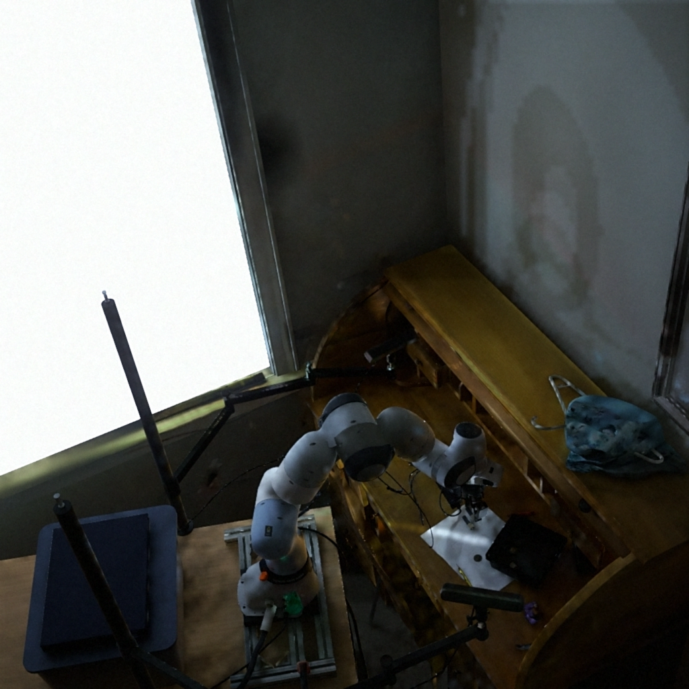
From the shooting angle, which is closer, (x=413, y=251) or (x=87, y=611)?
(x=87, y=611)

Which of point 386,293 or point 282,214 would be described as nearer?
point 282,214

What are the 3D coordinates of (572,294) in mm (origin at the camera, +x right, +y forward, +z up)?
(614, 2582, 135)

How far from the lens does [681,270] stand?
2.052m

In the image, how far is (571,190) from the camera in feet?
7.860

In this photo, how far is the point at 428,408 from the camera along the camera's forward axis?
3.142 m

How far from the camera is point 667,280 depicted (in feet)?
7.122

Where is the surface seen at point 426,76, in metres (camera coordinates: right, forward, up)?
(0.237, 2.782, 0.776)

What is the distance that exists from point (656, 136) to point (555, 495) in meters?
0.990

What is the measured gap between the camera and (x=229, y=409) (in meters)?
2.924

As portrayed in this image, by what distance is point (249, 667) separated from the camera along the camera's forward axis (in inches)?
96.63

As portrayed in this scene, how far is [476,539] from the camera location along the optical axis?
274.3 cm

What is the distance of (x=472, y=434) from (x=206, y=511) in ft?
4.346

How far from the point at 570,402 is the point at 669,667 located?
0.852m

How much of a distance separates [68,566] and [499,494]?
4.064 feet

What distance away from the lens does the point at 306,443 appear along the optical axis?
2.201m

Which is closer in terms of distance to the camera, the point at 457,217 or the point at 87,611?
the point at 87,611

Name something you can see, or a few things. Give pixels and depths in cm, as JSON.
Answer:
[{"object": "black square tray", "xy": [538, 553], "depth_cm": 268.1}, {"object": "blue cloth", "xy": [599, 418], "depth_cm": 234.7}]
